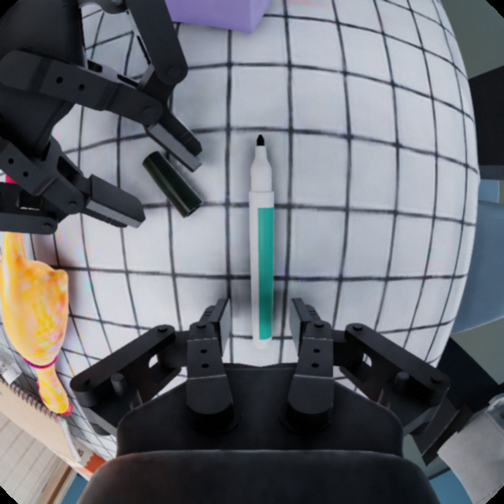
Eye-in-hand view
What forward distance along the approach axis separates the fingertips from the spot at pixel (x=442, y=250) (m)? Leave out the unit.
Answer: 0.009
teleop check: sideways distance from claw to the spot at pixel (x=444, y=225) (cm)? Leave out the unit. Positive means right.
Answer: +14.4
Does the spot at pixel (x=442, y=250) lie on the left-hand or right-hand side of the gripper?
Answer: right
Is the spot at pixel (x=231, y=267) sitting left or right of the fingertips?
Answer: left
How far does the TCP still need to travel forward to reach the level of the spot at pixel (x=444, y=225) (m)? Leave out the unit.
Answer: 0.007
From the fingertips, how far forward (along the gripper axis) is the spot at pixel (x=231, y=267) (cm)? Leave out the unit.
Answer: 1.0
